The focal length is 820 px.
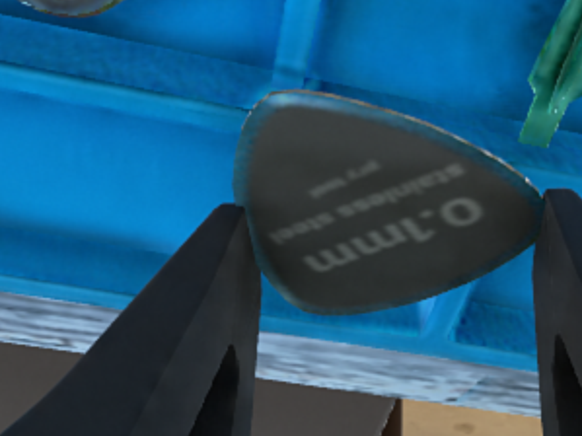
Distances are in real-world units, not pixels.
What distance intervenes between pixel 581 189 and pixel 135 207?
0.252 feet

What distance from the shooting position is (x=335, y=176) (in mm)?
84

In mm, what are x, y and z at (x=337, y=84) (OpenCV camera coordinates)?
(7, -20, 125)

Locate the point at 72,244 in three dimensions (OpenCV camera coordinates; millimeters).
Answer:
(-39, 4, 156)

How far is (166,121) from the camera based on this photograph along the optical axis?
0.441ft

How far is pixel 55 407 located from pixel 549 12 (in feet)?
0.28

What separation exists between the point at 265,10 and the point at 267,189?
4.1cm

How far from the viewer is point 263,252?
94 millimetres

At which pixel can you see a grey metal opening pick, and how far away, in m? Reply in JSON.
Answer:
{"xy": [450, 218], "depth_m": 0.086}

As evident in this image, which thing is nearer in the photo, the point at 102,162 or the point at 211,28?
the point at 211,28

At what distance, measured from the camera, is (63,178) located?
0.15 metres

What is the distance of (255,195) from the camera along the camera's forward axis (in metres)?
0.09

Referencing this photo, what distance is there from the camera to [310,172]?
8.4 centimetres

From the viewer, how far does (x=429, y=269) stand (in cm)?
9.3

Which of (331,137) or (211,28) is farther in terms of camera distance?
(211,28)

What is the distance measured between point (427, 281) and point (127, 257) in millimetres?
76

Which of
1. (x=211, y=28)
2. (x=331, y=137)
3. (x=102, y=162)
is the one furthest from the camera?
(x=102, y=162)

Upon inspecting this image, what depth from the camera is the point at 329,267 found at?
0.311 ft
